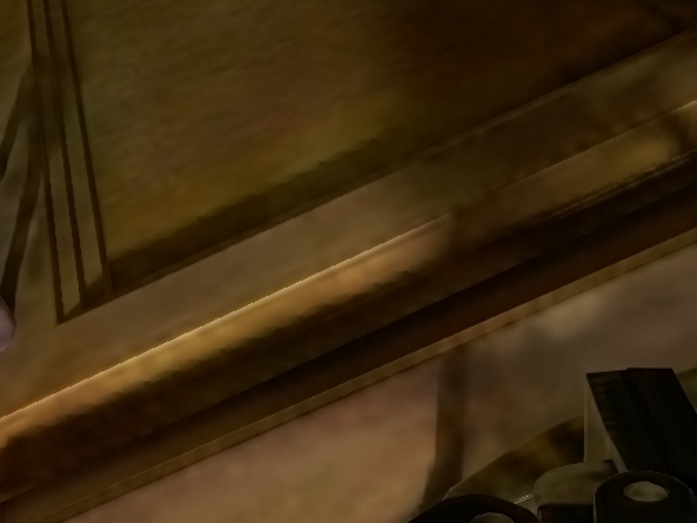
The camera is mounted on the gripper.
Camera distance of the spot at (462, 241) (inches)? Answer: 11.8 inches.
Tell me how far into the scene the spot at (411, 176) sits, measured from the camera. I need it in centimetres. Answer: 32.1 centimetres.
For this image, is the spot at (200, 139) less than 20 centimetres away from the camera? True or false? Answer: False.
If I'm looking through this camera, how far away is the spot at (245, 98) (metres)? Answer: 0.407 metres.
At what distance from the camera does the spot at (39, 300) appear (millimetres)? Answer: 339 millimetres.
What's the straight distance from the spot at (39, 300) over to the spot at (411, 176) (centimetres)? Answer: 12.1 centimetres.
